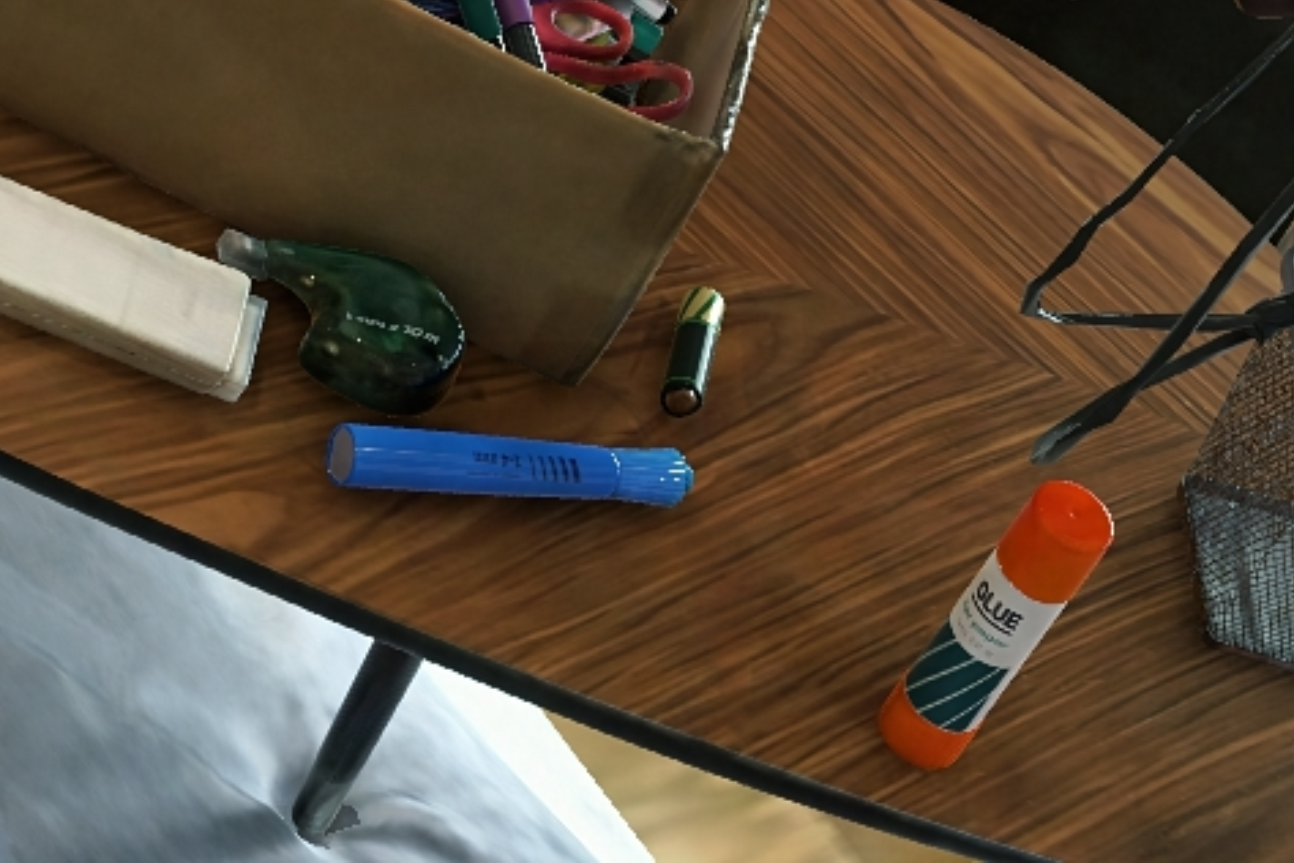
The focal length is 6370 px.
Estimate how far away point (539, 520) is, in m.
1.930
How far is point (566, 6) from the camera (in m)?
2.027
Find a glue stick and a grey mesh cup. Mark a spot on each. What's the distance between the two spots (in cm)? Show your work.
Glue stick: pixel (929, 697), depth ~ 191.2 cm
Grey mesh cup: pixel (1284, 596), depth ~ 205.7 cm
Gap in the image plane ~ 12.2 cm
Depth gap = 205.7 - 191.2 = 14.5 cm
Total distance = sqrt(gap in the image plane**2 + depth gap**2) = sqrt(12.2**2 + 14.5**2) = 18.9 cm
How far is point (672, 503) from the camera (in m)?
1.952
